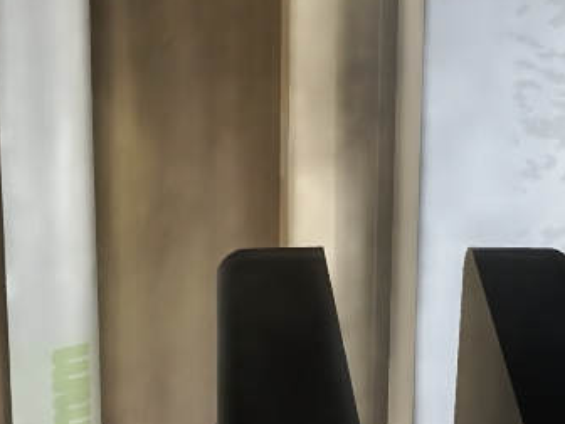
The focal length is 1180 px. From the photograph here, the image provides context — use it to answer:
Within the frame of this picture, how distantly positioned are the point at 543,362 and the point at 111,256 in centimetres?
16.9

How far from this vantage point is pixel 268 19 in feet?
0.712

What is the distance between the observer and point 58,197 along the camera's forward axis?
8.34 inches

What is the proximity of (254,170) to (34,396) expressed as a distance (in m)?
0.058

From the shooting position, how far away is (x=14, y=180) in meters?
0.210

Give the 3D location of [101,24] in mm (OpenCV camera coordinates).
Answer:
(-33, -35, 217)

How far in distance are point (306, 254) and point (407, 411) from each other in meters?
0.058

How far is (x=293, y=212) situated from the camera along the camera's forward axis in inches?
5.65

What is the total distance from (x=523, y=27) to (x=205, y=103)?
0.363 ft

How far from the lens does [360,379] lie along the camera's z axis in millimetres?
149

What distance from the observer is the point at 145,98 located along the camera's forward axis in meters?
0.220

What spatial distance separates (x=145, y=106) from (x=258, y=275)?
149mm

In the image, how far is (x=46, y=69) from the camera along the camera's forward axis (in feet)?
0.677

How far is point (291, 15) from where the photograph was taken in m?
0.138

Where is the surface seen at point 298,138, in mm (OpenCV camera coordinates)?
(2, -9, 141)

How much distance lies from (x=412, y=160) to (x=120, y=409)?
125 millimetres

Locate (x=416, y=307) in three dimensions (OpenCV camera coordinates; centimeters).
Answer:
(1.4, 1.0, 12.4)

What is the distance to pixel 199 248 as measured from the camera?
22.7 cm
